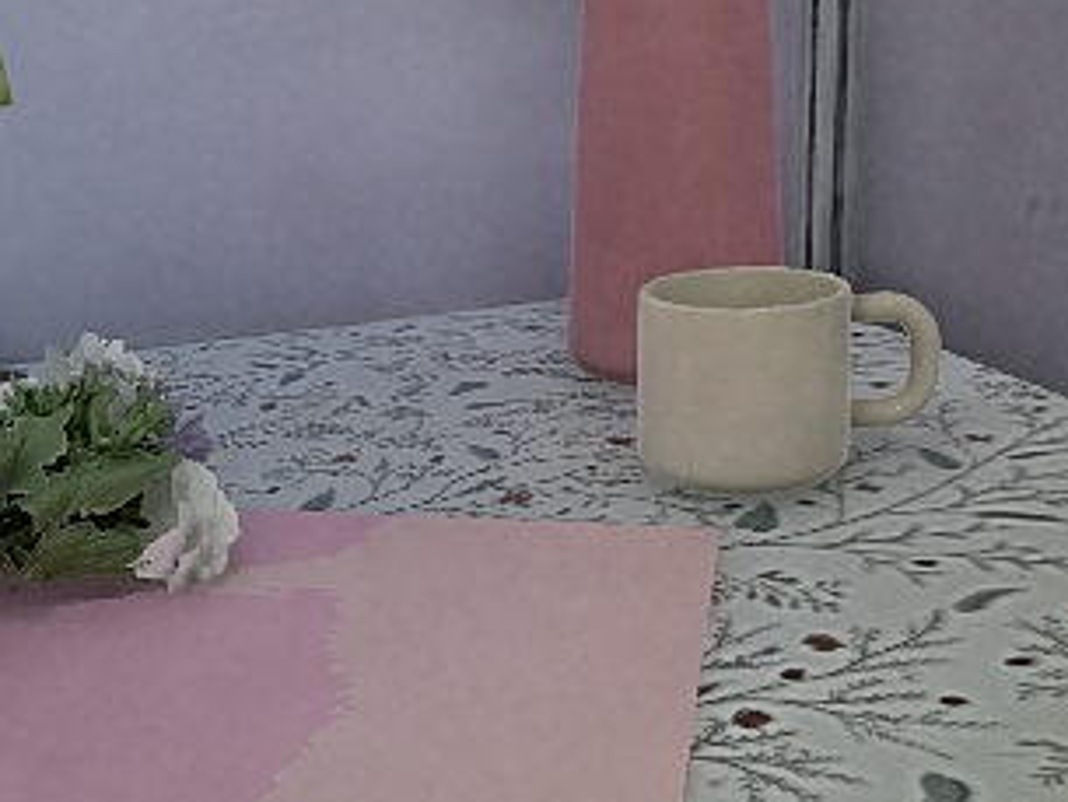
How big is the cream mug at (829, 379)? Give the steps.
Actual size ~ 13.1 cm
Edges: (637, 379), (937, 379)
Size in pixels = 937 - 637 = 300 px
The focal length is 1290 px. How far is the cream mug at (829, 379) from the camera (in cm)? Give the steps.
Depth = focal length * actual size / size in pixels = 1290 * 13.1 / 300 = 56.3 cm
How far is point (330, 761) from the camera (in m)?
0.382
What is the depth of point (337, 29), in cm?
88.6
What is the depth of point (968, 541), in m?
0.503
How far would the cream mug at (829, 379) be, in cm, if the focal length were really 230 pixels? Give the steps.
Depth = focal length * actual size / size in pixels = 230 * 13.1 / 300 = 10.0 cm
